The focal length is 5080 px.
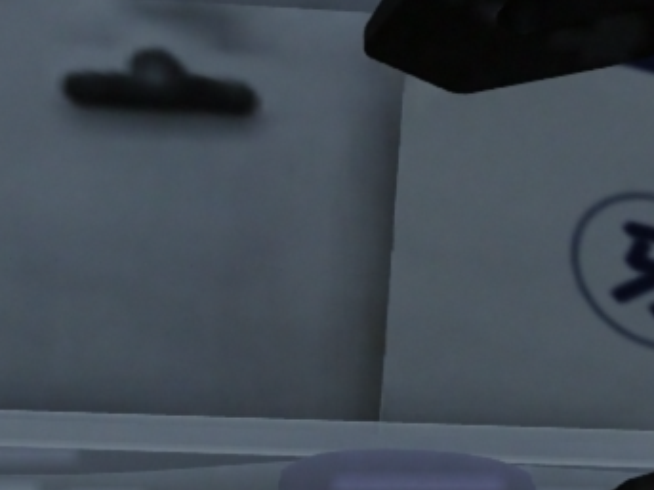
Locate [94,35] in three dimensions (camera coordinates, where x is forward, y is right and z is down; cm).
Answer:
(64.4, -3.0, -2.7)

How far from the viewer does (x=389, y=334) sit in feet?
1.994

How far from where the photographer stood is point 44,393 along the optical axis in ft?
2.009

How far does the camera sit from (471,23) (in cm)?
51.5

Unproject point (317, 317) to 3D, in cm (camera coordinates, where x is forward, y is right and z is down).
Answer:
(63.1, -0.1, 0.9)

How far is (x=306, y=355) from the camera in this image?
62.8 centimetres

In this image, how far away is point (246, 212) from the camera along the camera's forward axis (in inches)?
25.06

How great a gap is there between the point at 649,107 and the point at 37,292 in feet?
0.269

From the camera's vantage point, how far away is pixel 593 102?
63.7 cm

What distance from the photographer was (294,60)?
2.139 feet

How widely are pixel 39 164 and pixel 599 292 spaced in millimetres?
71

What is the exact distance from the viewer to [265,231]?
0.636 m

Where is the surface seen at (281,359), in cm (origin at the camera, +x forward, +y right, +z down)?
(62.6, -0.6, 1.4)

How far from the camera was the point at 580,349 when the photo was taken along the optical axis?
2.021 feet
